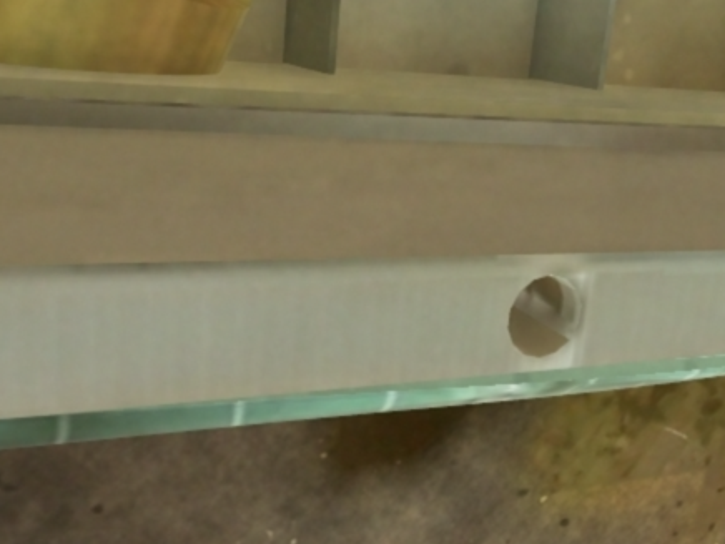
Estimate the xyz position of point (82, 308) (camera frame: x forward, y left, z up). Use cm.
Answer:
(7.7, 2.4, -0.3)

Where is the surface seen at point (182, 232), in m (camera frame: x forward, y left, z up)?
(0.089, 0.018, 0.004)

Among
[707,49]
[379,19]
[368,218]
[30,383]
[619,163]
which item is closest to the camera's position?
[30,383]

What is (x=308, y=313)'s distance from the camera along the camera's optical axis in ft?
0.281

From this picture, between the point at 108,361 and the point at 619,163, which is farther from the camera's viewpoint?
the point at 619,163

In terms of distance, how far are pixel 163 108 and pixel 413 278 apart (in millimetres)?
81

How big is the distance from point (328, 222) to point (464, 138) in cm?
8.5

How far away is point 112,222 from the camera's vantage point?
91 mm

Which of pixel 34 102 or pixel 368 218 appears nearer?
pixel 368 218

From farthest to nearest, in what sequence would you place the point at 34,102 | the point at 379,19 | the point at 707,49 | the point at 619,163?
the point at 707,49 > the point at 379,19 > the point at 619,163 > the point at 34,102

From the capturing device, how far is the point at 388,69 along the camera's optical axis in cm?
26.6

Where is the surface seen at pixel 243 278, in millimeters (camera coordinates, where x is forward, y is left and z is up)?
(82, 11, -1)

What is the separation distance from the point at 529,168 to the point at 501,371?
0.063 m

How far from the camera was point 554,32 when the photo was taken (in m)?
0.271

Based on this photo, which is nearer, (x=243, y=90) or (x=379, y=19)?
(x=243, y=90)

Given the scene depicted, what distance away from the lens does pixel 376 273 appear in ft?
0.286

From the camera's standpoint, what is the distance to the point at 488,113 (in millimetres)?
180

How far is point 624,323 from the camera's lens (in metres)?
0.101

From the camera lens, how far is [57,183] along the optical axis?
0.347 ft

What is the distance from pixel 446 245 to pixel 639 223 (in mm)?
33

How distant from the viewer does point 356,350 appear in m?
0.089

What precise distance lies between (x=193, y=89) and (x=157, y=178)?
0.155 ft
